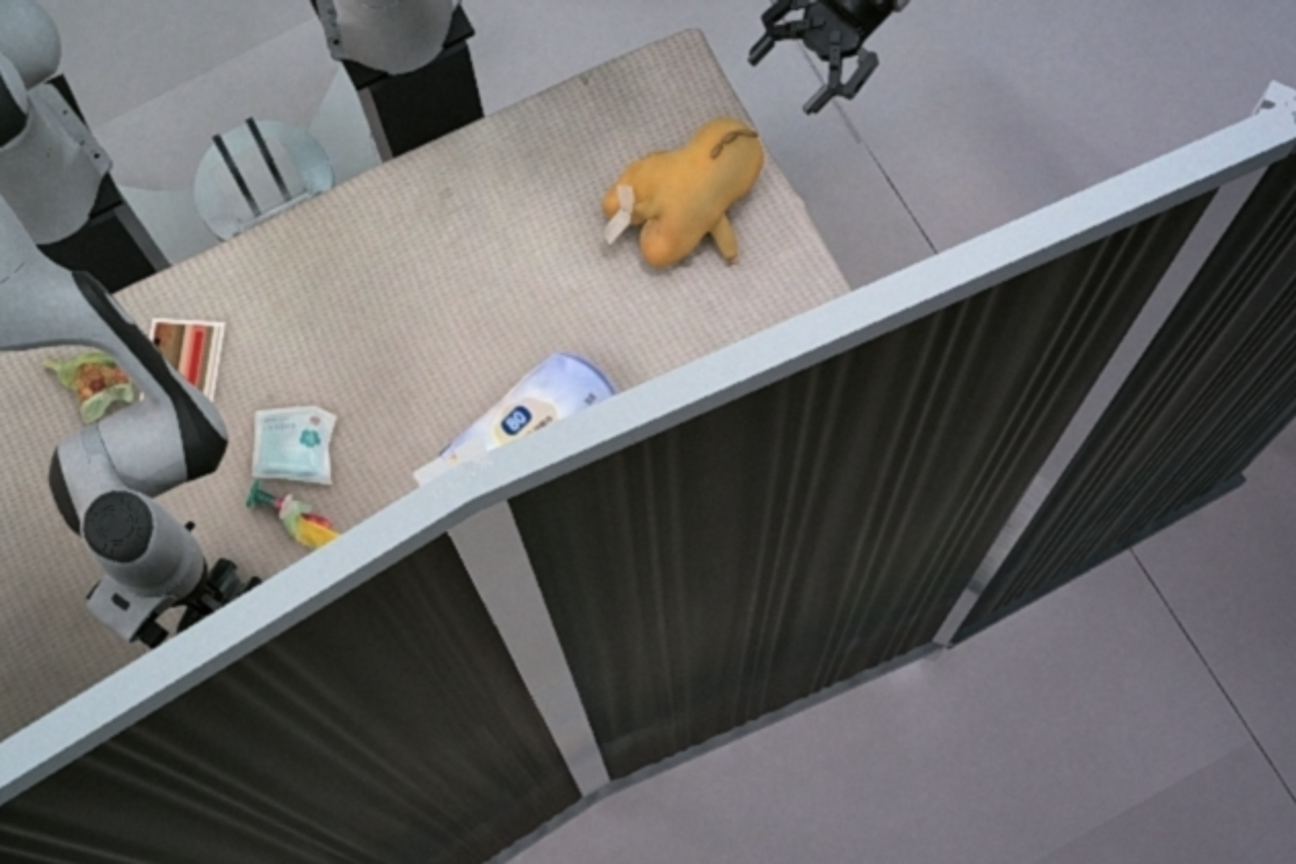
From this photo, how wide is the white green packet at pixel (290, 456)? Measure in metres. 0.09 metres
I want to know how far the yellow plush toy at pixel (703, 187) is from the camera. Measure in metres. 2.28 metres
